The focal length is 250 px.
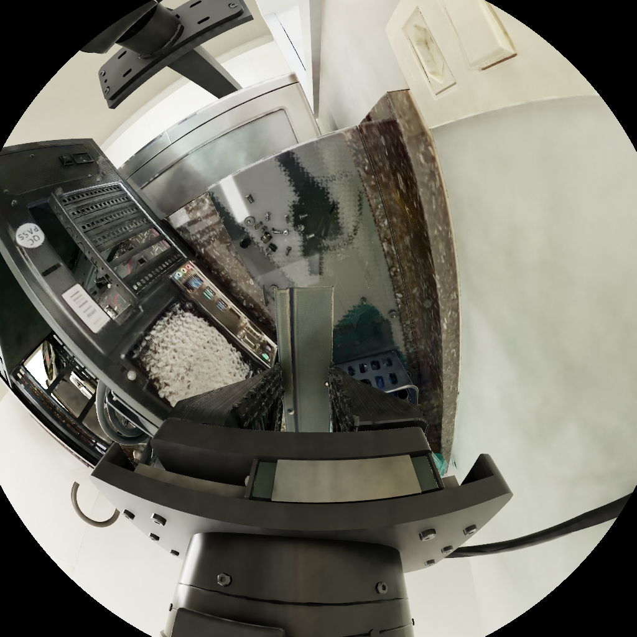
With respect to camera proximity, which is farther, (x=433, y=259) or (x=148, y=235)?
(x=148, y=235)

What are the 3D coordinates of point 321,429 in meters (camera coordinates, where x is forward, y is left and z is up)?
(0.150, -0.002, -0.072)

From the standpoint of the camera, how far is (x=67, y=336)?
10.3 cm

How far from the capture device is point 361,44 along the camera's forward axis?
117 mm

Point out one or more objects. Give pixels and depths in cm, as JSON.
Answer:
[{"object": "curved tube", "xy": [116, 512], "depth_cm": 41.8}]

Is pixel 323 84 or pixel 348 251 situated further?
pixel 323 84

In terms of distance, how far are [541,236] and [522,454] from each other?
144 mm

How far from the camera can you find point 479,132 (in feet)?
0.252

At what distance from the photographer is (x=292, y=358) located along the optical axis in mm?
131

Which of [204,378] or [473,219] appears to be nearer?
[473,219]

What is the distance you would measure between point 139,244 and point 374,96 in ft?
1.025

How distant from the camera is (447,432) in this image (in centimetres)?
29.9

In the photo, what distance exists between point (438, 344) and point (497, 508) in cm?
20.2

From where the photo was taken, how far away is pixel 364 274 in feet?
0.967

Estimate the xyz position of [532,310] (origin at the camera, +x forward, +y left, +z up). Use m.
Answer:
(0.091, -0.106, 0.004)

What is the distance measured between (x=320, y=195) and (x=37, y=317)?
46.1 centimetres

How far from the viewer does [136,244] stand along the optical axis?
0.241 metres

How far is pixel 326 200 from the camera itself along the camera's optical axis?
9.78 inches
